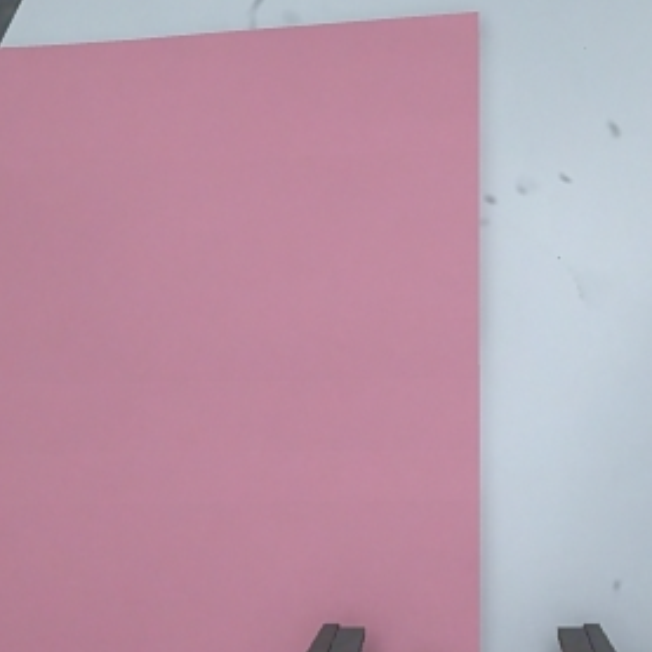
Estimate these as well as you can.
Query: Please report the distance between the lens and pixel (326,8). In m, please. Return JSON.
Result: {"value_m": 0.280}
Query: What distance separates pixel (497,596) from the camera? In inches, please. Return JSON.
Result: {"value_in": 6.6}
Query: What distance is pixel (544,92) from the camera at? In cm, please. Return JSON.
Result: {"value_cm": 23.7}
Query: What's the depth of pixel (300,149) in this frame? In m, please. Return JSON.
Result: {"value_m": 0.254}
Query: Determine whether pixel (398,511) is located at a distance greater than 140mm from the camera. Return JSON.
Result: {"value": true}
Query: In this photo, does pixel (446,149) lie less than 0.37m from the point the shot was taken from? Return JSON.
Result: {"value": true}
